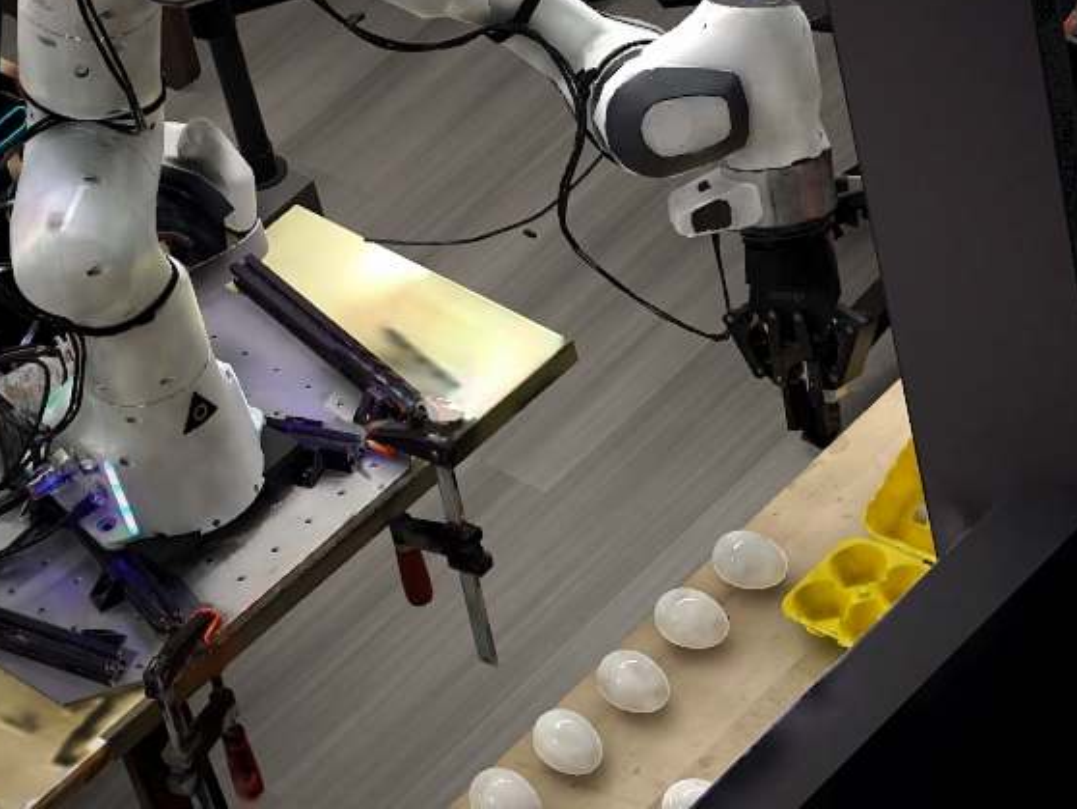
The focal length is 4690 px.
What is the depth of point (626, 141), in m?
3.570
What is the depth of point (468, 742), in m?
5.018
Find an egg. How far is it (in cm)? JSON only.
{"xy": [763, 558], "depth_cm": 374.0}
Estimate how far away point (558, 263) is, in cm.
557.1
